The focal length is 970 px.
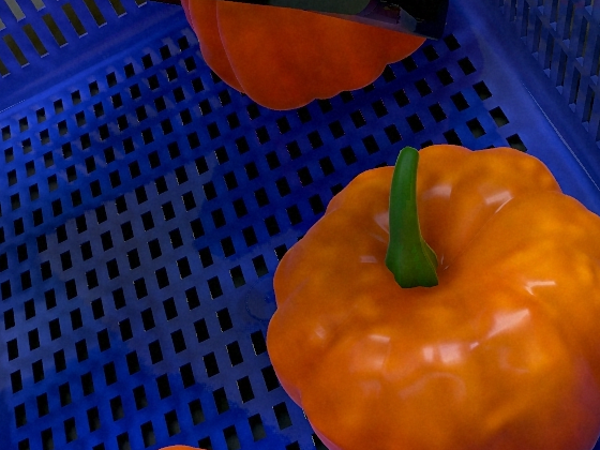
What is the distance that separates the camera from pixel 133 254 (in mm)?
301

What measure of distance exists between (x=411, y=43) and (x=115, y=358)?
123 mm

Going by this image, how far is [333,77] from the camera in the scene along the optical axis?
278 mm

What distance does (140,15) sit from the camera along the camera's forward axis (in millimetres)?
351

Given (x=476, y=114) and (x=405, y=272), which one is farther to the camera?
(x=476, y=114)

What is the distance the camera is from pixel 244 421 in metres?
0.25

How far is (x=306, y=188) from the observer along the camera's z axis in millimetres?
286

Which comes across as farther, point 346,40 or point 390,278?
point 346,40

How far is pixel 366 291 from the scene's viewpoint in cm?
20.8

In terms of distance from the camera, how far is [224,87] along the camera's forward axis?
1.059 ft

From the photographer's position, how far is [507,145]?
0.27 m

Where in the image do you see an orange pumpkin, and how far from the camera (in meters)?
[468,287], 0.202 meters

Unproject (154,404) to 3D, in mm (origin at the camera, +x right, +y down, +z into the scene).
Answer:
(-39, 48, 262)

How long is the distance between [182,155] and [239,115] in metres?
0.02

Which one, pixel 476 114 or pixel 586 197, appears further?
pixel 476 114

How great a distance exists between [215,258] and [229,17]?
0.225ft

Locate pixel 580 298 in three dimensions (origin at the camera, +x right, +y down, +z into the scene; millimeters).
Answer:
(55, 14, 193)
